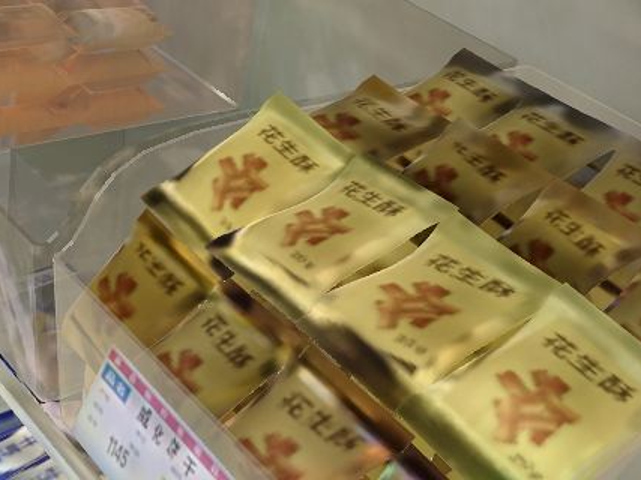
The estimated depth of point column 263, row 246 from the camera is 43 centimeters.
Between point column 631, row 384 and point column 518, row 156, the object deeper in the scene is point column 518, row 156.
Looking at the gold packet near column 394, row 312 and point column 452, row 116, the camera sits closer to the gold packet near column 394, row 312.
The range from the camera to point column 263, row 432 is 41 centimeters.
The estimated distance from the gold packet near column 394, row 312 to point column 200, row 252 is 10 centimeters.
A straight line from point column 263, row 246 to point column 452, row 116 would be 15 centimeters long.
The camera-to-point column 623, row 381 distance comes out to 38 centimeters.
